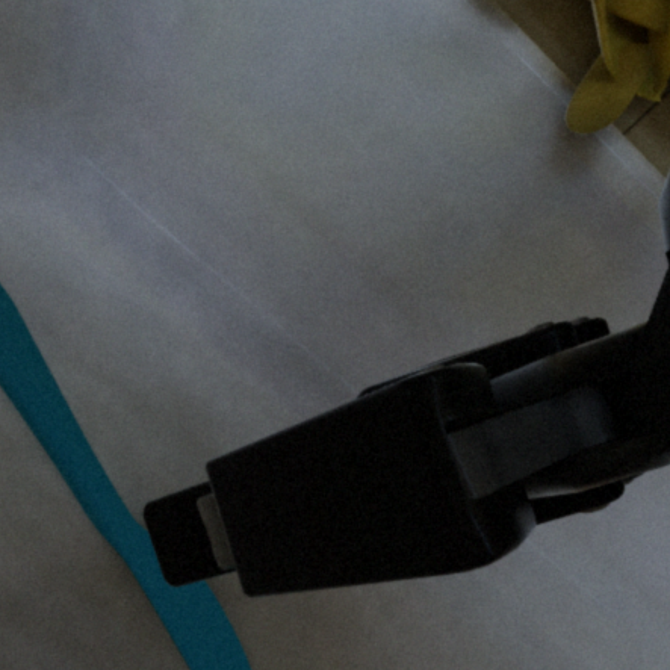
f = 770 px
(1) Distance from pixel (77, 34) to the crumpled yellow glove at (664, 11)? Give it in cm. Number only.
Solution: 20.5
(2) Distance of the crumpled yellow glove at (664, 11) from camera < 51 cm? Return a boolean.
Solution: true
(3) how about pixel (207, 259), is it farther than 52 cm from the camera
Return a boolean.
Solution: false
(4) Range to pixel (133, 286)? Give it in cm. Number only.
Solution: 30.6
